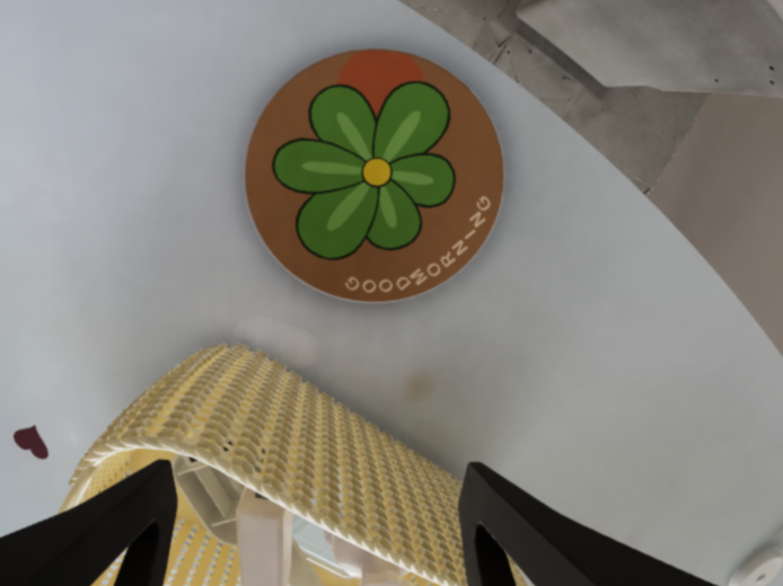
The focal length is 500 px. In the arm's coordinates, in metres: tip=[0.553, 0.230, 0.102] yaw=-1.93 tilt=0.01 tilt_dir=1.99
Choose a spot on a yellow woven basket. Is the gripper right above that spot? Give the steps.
Yellow woven basket: at (269, 401)
Going straight down, the gripper lands at: (328, 310)
Gap right in the picture ≈ -0.019 m
Gap up in the picture ≈ -0.016 m
Picture right, in the arm's axes = (cos(yaw), sin(yaw)) = (cos(-1.93), sin(-1.93)) = (-0.352, -0.936)
Picture up, in the arm's axes = (-sin(yaw), cos(yaw)) = (0.936, -0.352)
Move = gap right · picture right + gap up · picture up = -0.019 · (-0.352, -0.936) + (-0.016) · (0.936, -0.352) = (-0.008, 0.023) m
New position = tip + move = (0.553, 0.230) + (-0.008, 0.023) = (0.545, 0.253) m
Distance to move = √((-0.008)² + 0.023²) = 0.024 m
Lined up (within 0.02 m)? 0.024 ≥ 0.02, so no
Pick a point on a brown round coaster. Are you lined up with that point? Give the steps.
Brown round coaster: at (392, 178)
Going straight down, the gripper lands at: (328, 310)
Gap right in the picture ≈ 0.021 m
Gap up in the picture ≈ 0.057 m
Picture right, in the arm's axes = (cos(yaw), sin(yaw)) = (cos(-1.93), sin(-1.93)) = (-0.352, -0.936)
Picture up, in the arm's axes = (-sin(yaw), cos(yaw)) = (0.936, -0.352)
Move = gap right · picture right + gap up · picture up = 0.021 · (-0.352, -0.936) + 0.057 · (0.936, -0.352) = (0.046, -0.040) m
New position = tip + move = (0.553, 0.230) + (0.046, -0.040) = (0.599, 0.190) m
Distance to move = √(0.046² + (-0.040)²) = 0.061 m
Lined up (within 0.02 m)? 0.061 ≥ 0.02, so no
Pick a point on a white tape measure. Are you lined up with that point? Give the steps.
White tape measure: at (753, 574)
Going straight down, the gripper lands at: (328, 310)
Gap right in the picture ≈ 0.360 m
Gap up in the picture ≈ -0.208 m
Picture right, in the arm's axes = (cos(yaw), sin(yaw)) = (cos(-1.93), sin(-1.93)) = (-0.352, -0.936)
Picture up, in the arm's axes = (-sin(yaw), cos(yaw)) = (0.936, -0.352)
Move = gap right · picture right + gap up · picture up = 0.360 · (-0.352, -0.936) + (-0.208) · (0.936, -0.352) = (-0.321, -0.264) m
New position = tip + move = (0.553, 0.230) + (-0.321, -0.264) = (0.232, -0.034) m
Distance to move = √((-0.321)² + (-0.264)²) = 0.416 m
Lined up (within 0.02 m)? 0.416 ≥ 0.02, so no
